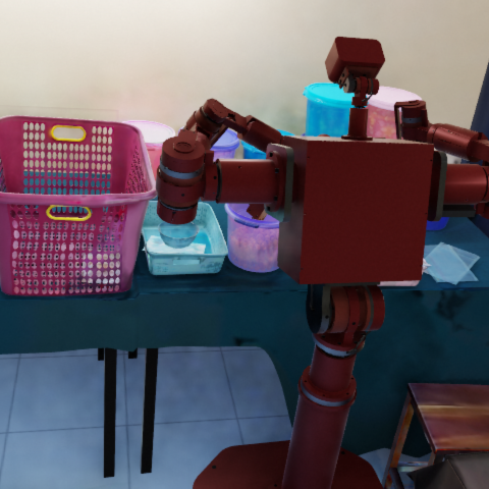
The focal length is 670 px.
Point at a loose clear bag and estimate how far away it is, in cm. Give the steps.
Location: (444, 265)
Endpoints: (427, 255), (468, 270)
Apparent span = √((468 − 427)² + (270 − 255)²) = 44 px
Physical span ≈ 13.4 cm
Depth = focal length × physical span ÷ apparent span = 670 × 13.4 ÷ 44 = 204.0 cm
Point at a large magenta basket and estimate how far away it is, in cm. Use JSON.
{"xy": [129, 137], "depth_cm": 204.0}
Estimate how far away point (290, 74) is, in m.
2.480
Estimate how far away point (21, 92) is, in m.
2.272
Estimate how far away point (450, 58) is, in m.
2.609
